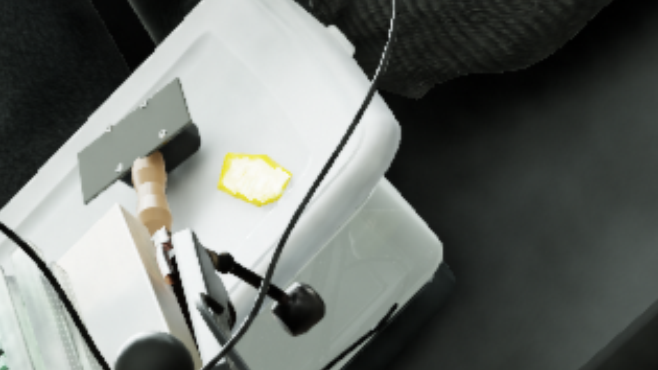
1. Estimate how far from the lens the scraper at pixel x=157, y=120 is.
around 2.8 metres
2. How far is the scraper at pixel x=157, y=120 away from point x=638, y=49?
around 0.3 metres
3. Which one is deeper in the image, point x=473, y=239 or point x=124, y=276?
point x=473, y=239
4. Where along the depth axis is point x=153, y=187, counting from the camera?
around 2.7 metres
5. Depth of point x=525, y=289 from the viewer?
around 2.6 metres
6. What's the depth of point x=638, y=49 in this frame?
around 2.7 metres
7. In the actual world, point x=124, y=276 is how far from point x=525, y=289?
around 0.4 metres
